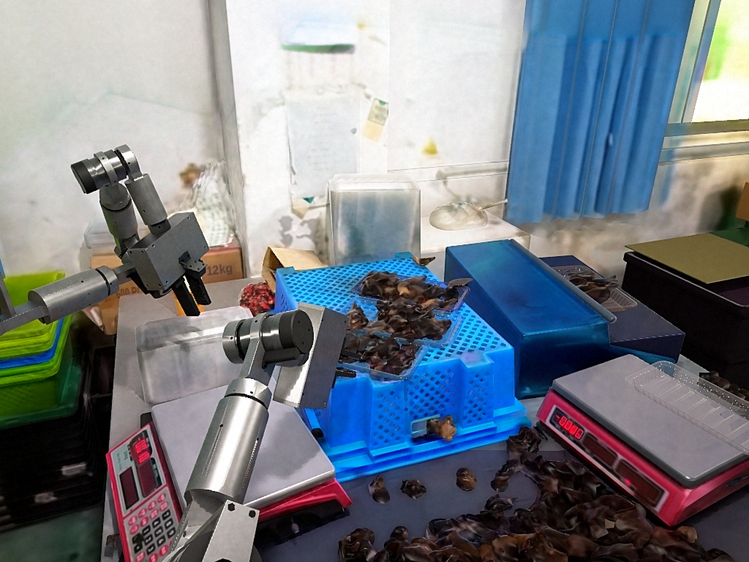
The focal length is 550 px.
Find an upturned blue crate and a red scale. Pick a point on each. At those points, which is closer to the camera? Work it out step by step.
Upturned blue crate: at (346, 418), depth ≈ 98.3 cm
Red scale: at (667, 473), depth ≈ 87.2 cm
Comparison: 87.2 < 98.3
Closer: red scale
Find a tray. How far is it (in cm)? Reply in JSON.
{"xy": [672, 381], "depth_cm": 106.2}
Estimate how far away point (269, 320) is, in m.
0.62
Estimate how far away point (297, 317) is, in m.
0.61
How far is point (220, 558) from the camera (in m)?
0.36
